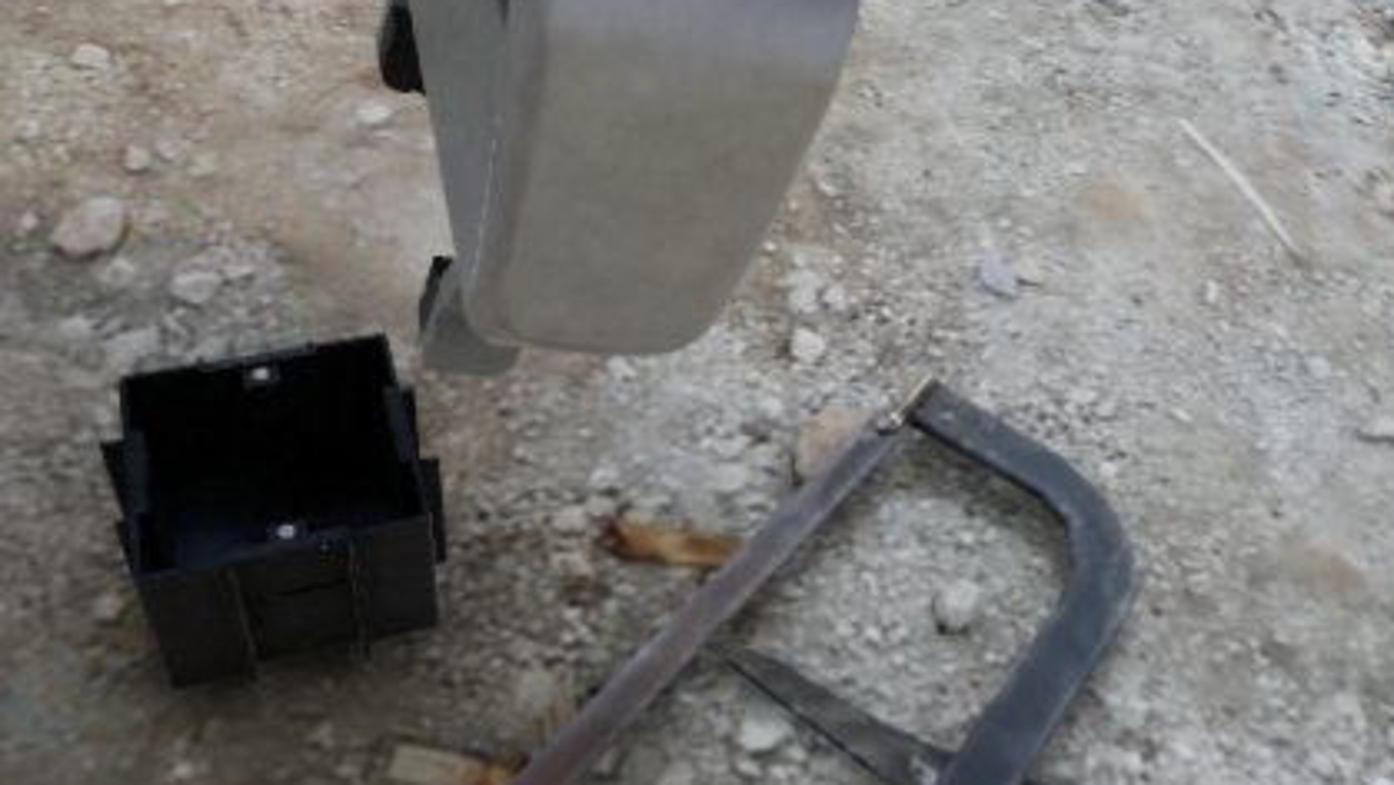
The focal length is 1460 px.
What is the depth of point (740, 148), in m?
0.213
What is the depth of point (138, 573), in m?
0.325
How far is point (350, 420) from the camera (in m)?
0.403
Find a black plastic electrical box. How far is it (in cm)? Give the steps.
Position in the image: (301, 523)
Edges: (252, 356), (303, 651)
Apparent size = √((303 - 252)² + (651 - 356)²) = 299 px
True size ≈ 7.6 cm
Distance from the camera = focal length × true size / apparent size = 1460 × 7.6 / 299 = 37.1 cm
